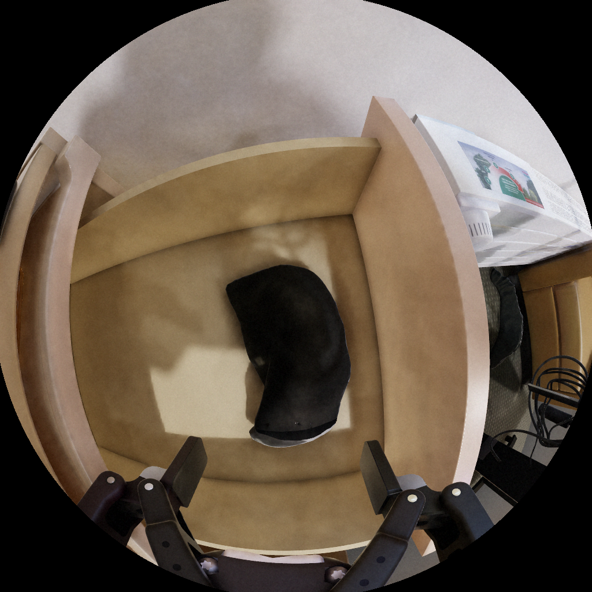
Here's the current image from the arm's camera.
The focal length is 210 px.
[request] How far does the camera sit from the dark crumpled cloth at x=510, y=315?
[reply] Around 65.8 centimetres.
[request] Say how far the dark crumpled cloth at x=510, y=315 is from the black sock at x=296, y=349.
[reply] About 120.6 centimetres.
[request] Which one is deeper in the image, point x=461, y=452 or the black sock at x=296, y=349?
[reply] The black sock at x=296, y=349, by depth.
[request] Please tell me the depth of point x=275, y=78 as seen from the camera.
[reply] It's roughly 12.8 centimetres from the lens.
